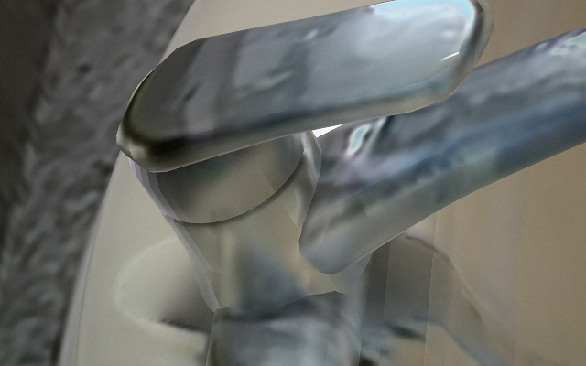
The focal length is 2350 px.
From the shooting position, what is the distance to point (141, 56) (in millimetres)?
746

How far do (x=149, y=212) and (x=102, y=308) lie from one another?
0.034 m

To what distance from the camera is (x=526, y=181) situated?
0.709 m

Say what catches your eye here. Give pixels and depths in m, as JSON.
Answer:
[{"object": "silver tap handle", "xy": [190, 164], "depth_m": 0.584}]

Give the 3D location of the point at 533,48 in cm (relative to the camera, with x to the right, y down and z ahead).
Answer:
(5.9, -3.3, 58.0)

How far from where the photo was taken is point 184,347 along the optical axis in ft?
2.113

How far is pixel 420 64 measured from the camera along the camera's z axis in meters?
0.514

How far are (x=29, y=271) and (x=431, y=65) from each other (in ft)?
0.742

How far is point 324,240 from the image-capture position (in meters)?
0.605

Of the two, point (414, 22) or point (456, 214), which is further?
point (456, 214)

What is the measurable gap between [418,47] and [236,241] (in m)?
0.104

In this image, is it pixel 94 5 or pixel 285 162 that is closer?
pixel 285 162

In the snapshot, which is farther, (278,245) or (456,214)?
(456,214)

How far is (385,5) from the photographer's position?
1.775 feet

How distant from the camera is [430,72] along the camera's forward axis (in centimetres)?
51.1

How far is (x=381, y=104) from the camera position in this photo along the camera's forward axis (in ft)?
1.716

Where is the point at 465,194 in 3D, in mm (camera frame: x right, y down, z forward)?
(43, 3, 590)

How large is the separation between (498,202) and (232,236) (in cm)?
12.1
